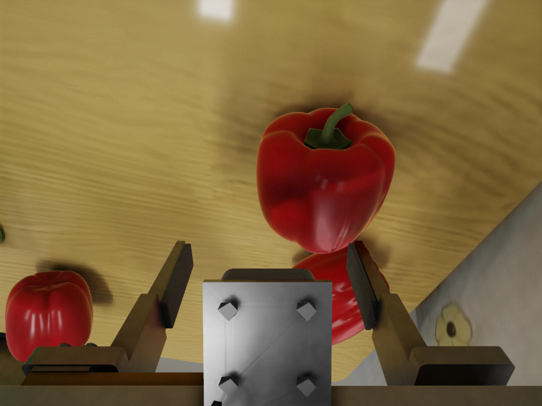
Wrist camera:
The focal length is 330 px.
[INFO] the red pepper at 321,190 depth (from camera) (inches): 6.3
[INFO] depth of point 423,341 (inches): 4.2
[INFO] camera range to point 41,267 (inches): 13.7
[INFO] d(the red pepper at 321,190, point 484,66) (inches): 5.1
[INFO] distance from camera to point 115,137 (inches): 9.4
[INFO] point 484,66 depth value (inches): 7.7
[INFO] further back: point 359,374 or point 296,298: point 359,374
